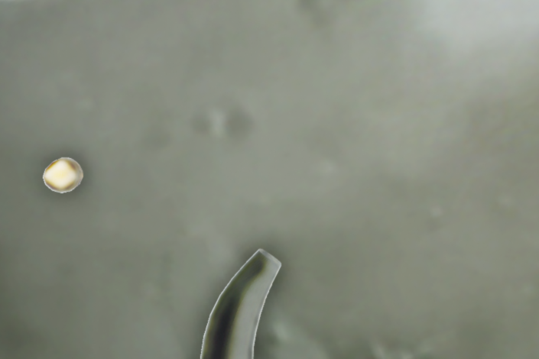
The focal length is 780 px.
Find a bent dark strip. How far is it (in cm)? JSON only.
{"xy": [224, 320], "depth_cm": 25.7}
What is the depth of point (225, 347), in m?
0.258
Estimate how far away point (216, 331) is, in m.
0.258
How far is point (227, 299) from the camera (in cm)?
25.7
